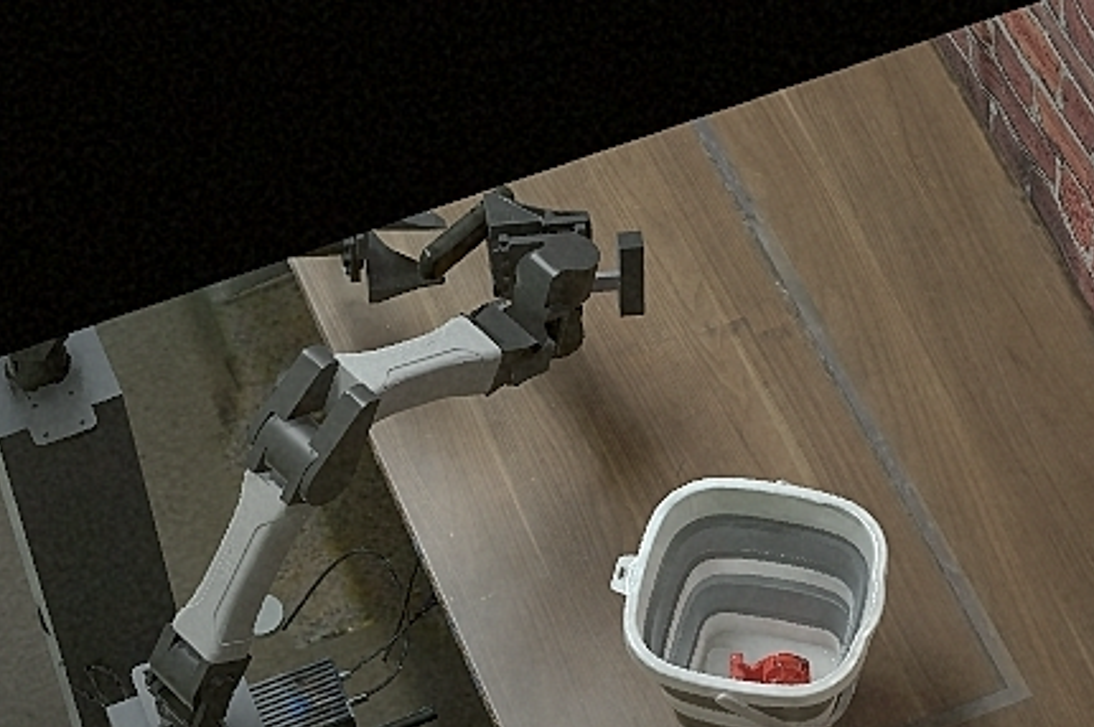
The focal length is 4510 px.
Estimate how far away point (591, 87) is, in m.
2.855
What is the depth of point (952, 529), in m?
4.556
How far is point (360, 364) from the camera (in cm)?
427.4
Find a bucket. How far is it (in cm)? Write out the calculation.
Position in the image: (759, 583)
Opposite edges: (615, 570), (867, 654)
Size in the image = sqrt((867 - 615)**2 + (654 - 570)**2) = 266 px
Physical size ~ 26.4 cm
Depth = focal length * physical size / size in the image = 4510 * 26.4 / 266 = 447.6 cm
